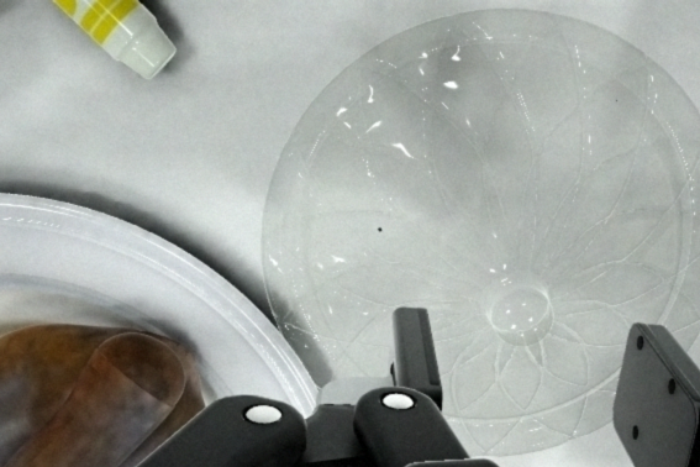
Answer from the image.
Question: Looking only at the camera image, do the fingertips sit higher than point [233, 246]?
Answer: No.

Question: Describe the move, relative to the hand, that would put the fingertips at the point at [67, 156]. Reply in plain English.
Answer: Move the gripper 10.9 centimeters left, 2.2 centimeters up and 7.8 centimeters forward.

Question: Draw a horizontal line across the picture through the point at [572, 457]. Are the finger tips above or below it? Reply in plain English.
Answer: In the picture, the finger tips are above the point at [572, 457].

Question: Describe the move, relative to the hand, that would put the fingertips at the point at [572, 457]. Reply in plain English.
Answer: Move the gripper 3.2 centimeters right, 7.0 centimeters down and 7.7 centimeters forward.

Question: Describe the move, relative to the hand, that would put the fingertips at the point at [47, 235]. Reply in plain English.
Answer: Move the gripper 11.3 centimeters left, 0.4 centimeters up and 6.7 centimeters forward.

